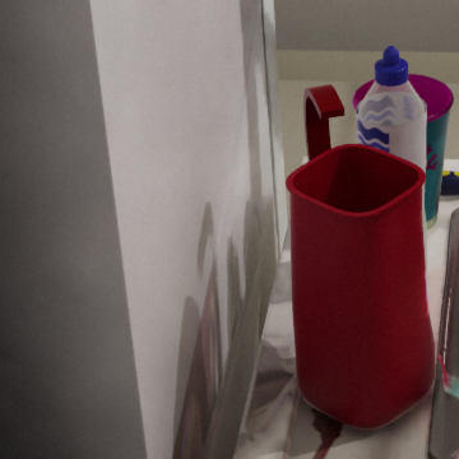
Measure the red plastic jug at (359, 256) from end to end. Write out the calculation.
Physical size ≈ 23.6 cm
Opposite edges: (353, 144), (369, 429)
Apparent size = √((369 − 353)² + (429 − 144)²) = 285 px
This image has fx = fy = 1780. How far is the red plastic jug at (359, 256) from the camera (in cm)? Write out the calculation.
Depth = focal length × physical size / apparent size = 1780 × 23.6 / 285 = 147.4 cm
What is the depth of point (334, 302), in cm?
142.8
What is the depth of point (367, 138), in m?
1.578
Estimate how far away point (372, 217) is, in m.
1.377
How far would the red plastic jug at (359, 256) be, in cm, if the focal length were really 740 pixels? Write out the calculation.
Depth = focal length × physical size / apparent size = 740 × 23.6 / 285 = 61.3 cm
